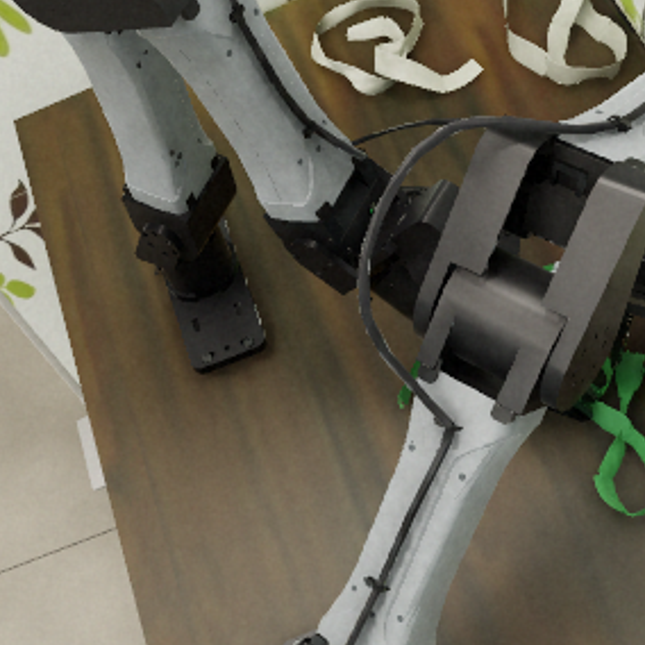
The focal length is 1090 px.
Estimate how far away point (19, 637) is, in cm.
173.7
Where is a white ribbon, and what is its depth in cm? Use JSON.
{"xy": [564, 14], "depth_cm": 100.9}
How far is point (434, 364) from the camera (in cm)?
58.3
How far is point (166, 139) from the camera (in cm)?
78.4
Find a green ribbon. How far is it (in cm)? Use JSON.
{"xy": [627, 364], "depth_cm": 87.5}
